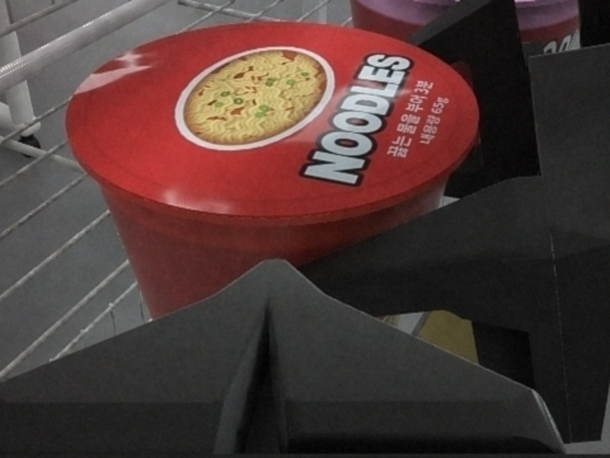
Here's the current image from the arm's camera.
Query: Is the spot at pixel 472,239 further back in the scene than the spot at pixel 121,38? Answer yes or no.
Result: No
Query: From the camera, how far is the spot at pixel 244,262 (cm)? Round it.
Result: Looks like 15 centimetres.
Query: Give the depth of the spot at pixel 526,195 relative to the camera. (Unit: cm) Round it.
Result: It's about 12 centimetres away.
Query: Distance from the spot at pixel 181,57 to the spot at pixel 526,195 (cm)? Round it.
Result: Best guess: 10 centimetres.
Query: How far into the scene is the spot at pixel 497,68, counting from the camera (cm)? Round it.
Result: Maybe 21 centimetres.
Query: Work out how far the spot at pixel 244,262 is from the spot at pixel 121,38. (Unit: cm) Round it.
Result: My estimate is 184 centimetres.
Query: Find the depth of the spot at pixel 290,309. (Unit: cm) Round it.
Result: I'd estimate 8 centimetres.
